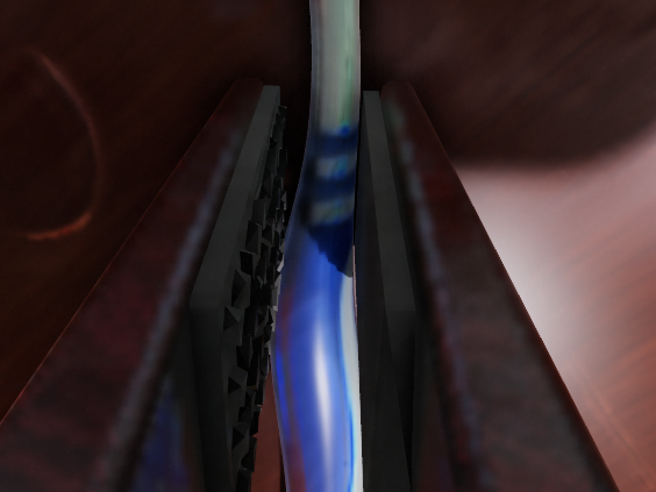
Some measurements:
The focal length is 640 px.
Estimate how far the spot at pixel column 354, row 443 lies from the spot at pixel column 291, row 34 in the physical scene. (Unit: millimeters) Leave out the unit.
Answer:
59
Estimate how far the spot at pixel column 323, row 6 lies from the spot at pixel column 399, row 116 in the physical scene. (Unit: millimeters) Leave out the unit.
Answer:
20
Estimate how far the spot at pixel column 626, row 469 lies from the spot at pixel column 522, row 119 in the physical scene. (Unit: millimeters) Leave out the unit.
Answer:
62
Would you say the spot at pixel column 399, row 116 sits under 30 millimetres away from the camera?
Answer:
No.
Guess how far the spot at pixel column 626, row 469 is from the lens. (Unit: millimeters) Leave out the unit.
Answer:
109
